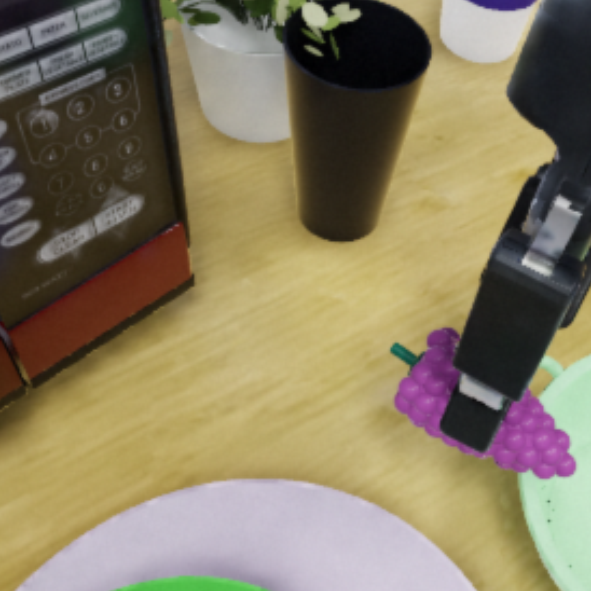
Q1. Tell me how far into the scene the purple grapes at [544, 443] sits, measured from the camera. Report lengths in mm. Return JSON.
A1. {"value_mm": 297}

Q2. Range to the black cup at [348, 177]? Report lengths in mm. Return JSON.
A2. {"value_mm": 439}

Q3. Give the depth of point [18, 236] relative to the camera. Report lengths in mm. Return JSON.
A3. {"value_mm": 332}

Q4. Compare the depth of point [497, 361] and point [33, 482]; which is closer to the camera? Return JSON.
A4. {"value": "point [497, 361]"}

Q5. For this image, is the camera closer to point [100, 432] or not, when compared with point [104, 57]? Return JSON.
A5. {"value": false}

